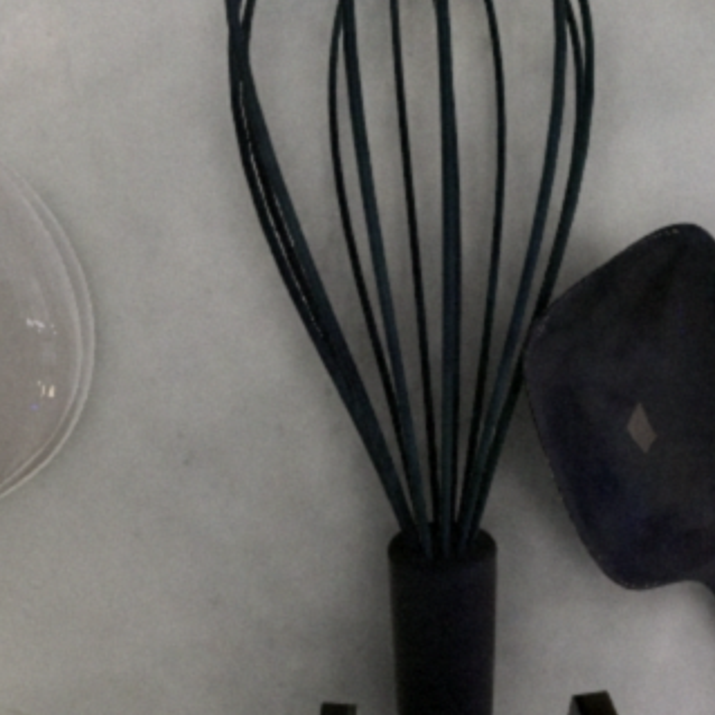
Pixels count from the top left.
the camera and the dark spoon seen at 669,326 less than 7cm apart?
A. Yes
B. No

B

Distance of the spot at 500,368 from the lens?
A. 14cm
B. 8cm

B

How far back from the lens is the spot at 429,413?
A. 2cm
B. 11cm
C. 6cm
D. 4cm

B

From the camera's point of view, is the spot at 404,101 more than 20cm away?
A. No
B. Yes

A

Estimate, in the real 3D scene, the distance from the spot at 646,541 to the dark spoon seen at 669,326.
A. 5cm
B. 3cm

A

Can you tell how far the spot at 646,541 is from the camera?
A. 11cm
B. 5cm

A

